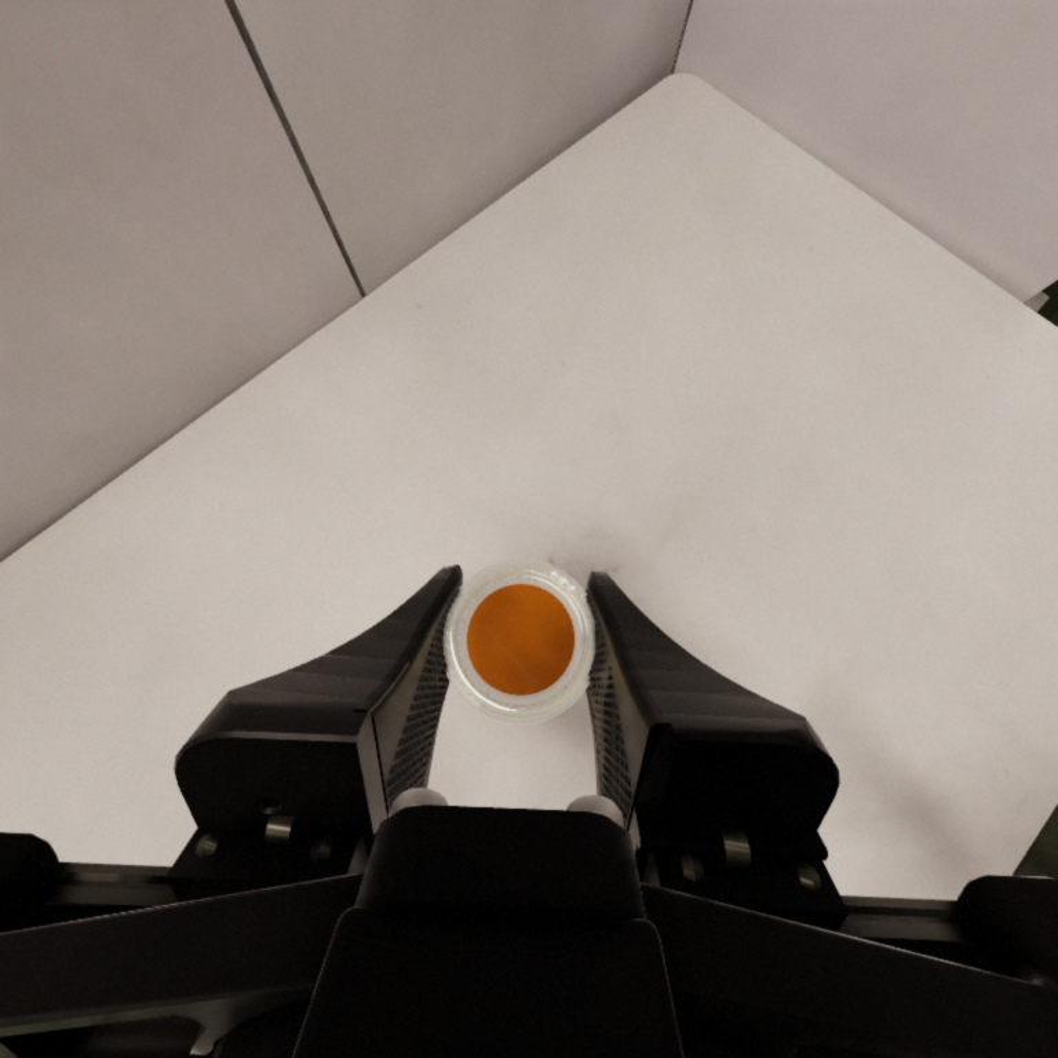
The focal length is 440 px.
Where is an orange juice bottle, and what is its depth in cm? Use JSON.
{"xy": [489, 653], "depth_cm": 15.0}
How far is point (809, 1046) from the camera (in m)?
0.047
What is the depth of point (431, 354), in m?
0.350
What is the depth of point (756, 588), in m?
0.308
